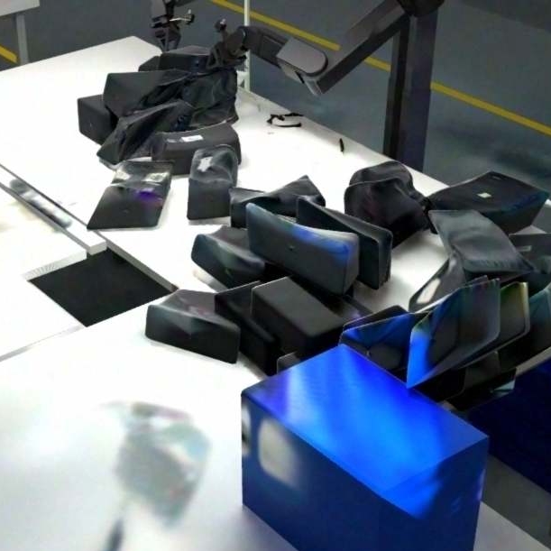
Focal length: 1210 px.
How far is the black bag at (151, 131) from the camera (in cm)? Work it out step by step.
True size ≈ 29.8 cm
Edges: (100, 148), (190, 119)
Size in pixels = sqrt((190 - 100)^2 + (148 - 119)^2) = 95 px
Distance = focal length * true size / size in pixels = 1210 * 29.8 / 95 = 379.6 cm
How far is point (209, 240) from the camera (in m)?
3.100
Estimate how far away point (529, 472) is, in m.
3.630
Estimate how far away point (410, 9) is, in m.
3.443
